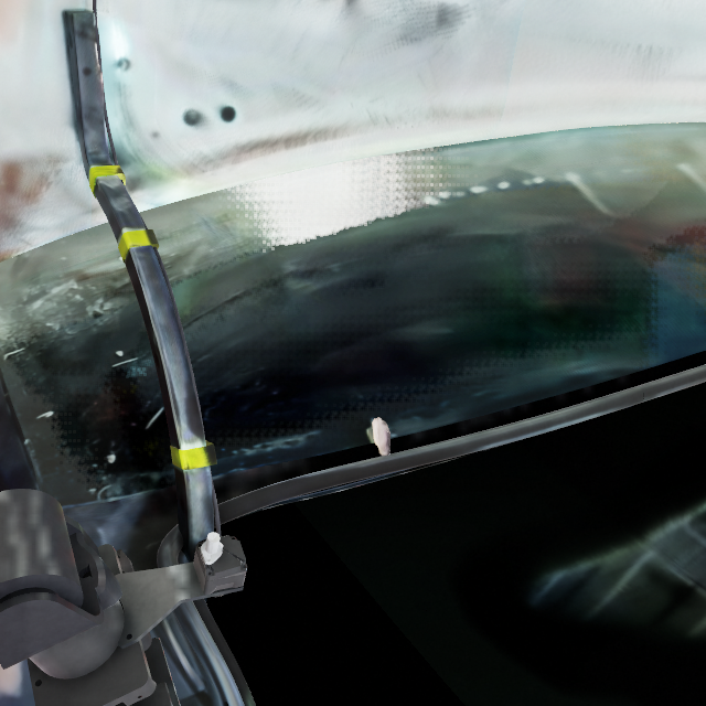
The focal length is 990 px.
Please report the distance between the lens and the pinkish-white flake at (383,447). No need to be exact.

roughly 92cm

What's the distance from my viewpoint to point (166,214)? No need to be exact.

roughly 109cm

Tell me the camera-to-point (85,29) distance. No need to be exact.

roughly 84cm

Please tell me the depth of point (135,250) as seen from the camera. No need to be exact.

roughly 80cm

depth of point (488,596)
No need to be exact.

roughly 172cm

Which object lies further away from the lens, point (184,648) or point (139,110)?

point (139,110)

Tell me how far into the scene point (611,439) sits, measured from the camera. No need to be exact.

roughly 186cm

